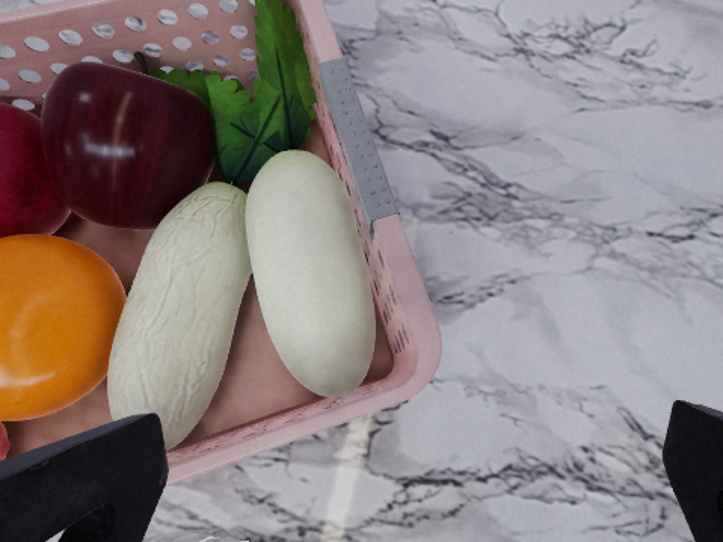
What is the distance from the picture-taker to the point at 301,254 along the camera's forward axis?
19.1 cm

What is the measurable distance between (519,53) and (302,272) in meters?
0.224

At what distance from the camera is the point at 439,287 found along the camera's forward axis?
0.239m

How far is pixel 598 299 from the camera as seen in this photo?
0.232 metres

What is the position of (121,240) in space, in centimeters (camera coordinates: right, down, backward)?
(-13.4, -1.8, -24.8)

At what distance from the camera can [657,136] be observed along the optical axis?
25.5 centimetres

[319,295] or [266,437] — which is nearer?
[266,437]

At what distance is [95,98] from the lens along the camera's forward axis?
0.189 metres

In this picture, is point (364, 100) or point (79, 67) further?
point (364, 100)

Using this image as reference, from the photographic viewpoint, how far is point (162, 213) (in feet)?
0.720

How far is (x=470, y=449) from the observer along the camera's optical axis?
0.218m

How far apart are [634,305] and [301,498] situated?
21.3 cm

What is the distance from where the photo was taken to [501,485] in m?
0.213

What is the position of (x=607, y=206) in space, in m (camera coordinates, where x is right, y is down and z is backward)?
(0.156, -0.041, -0.245)

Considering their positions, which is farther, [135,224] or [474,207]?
[474,207]

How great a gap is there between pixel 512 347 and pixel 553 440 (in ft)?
0.169

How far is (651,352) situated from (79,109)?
0.313 metres
